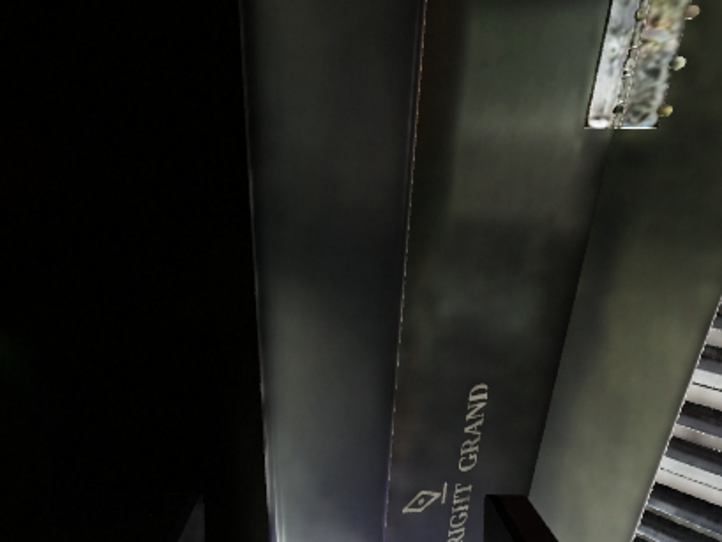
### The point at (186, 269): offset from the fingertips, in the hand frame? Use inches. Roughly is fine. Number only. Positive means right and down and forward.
[-2, -2, 2]

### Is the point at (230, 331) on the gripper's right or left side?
left

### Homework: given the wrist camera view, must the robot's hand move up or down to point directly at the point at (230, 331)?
up

